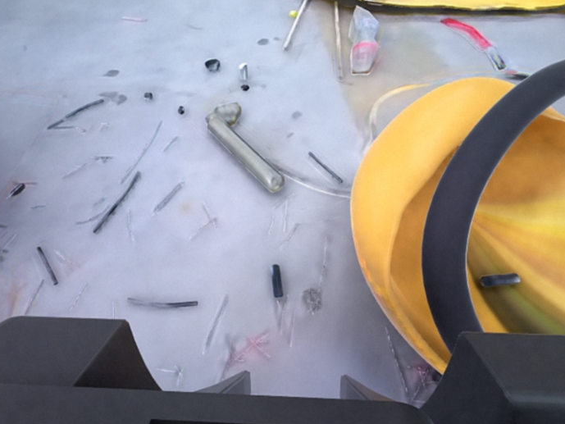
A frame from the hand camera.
### remaining TCP advance to the grey-green metallic rod at (x=265, y=172)? No need to be exact.
8 inches.

### Relative to my gripper, is the grey-green metallic rod at (x=265, y=172) on the left or the right?
Left.

### What's nearer the fingertips, the point at (x=125, y=290) or the point at (x=3, y=151)?
The point at (x=125, y=290).

### How far does the arm still need to advance before the fingertips are even with the point at (x=31, y=164)? No need to be exact.
8 inches.

### The point at (x=31, y=164), relative to the gripper: left side or right side?
Left.

